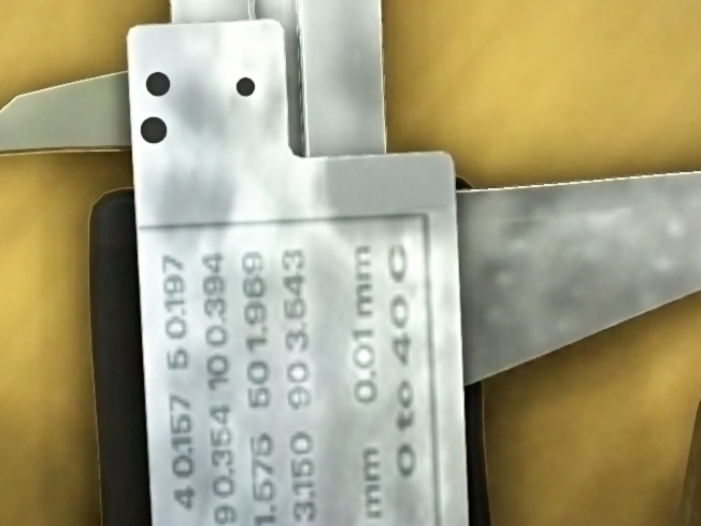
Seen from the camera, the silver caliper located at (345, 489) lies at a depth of 10 cm.
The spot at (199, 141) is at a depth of 10 cm.
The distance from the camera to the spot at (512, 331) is 10 cm.
